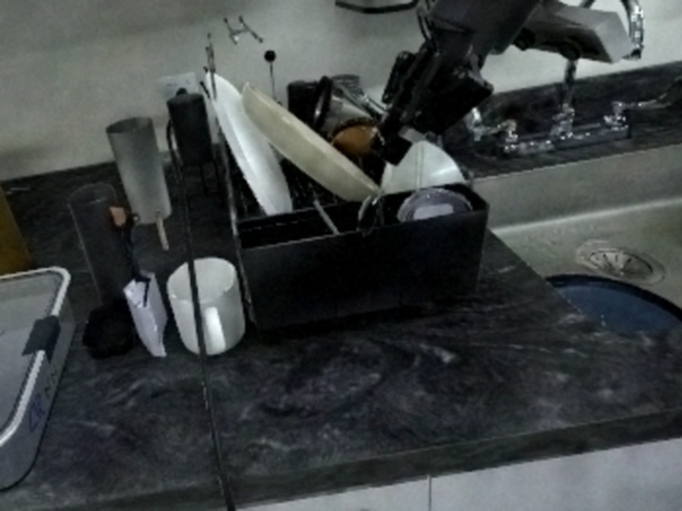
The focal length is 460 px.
Figure out whether the black rectangular container at (412, 267) or the grey tapered container at (149, 175) is nearer the camera.
Answer: black rectangular container
Roughly how far is the cream plate at (322, 165) from the spot at pixel (63, 16) in the actual scene? (in millimetres)
Answer: 580
Compare the depth of the spot at pixel (34, 241) and the spot at pixel (287, 230). Which is farther?
Answer: spot at pixel (34, 241)
What distance is the spot at pixel (63, 16) from the camera at? (in millimetres)
Answer: 647
